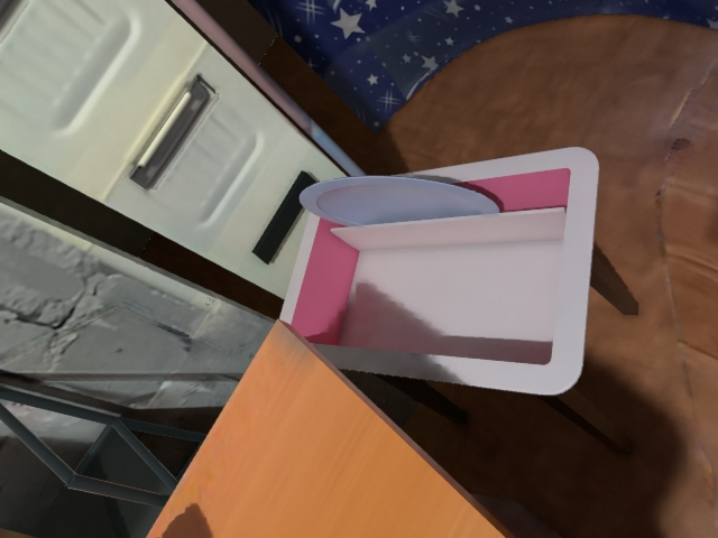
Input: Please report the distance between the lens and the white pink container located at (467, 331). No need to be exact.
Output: Approximately 71 centimeters.
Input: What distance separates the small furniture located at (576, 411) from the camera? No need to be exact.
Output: Somewhere near 73 centimeters.
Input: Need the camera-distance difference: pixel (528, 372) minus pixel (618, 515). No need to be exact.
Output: Looks like -37 centimeters.
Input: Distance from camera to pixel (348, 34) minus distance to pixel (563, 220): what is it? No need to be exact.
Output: Pixel (348, 34) is farther by 80 centimeters.
